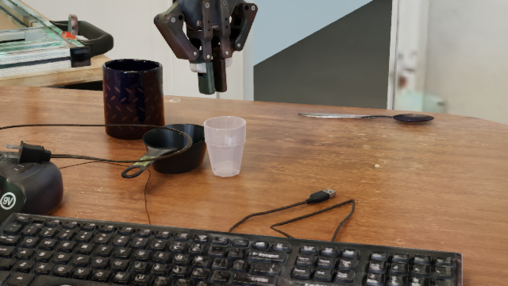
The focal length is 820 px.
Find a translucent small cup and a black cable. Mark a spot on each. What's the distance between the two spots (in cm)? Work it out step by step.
Translucent small cup: at (228, 140), depth: about 96.4 cm
Black cable: at (24, 155), depth: about 90.3 cm
Gap in the image plane: about 22.3 cm
Depth gap = 96.4 - 90.3 = 6.1 cm
Straight-line distance = sqrt(gap in the image plane^2 + depth gap^2) = sqrt(22.3^2 + 6.1^2) = 23.1 cm
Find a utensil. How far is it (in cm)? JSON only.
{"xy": [414, 117], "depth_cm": 117.6}
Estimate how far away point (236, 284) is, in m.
0.713
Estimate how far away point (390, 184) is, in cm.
96.0
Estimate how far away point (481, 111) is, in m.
2.439
